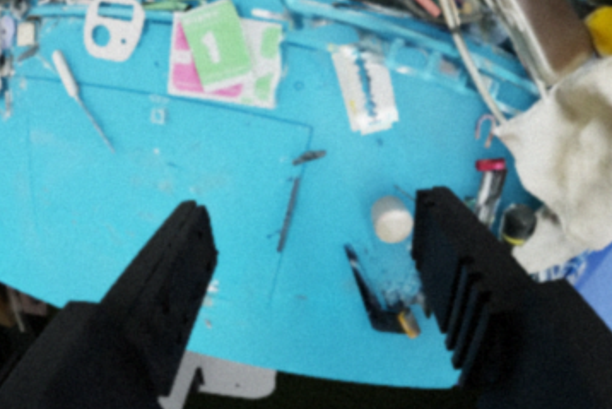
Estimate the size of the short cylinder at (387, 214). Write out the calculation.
Real size: about 2.3 cm
Edge pixels: (380, 198), (401, 241)
Apparent size = sqrt((401 - 380)^2 + (241 - 198)^2) = 48 px
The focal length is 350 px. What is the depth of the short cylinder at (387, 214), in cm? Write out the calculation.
Distance = focal length * real size / apparent size = 350 * 2.3 / 48 = 16.8 cm
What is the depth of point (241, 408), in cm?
148.1
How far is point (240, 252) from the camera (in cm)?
18.6
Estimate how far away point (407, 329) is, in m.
0.195
